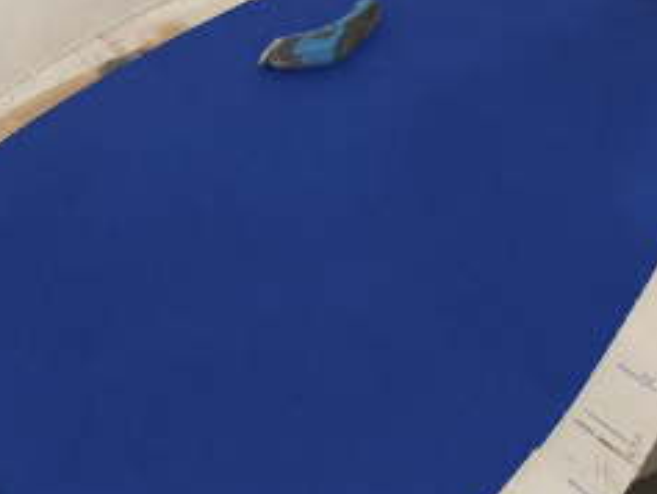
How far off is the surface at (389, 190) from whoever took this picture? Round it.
about 20 inches
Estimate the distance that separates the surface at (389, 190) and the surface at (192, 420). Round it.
about 11 inches
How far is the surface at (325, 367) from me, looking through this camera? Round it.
about 16 inches
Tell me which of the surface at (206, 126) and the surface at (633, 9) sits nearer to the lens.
the surface at (206, 126)
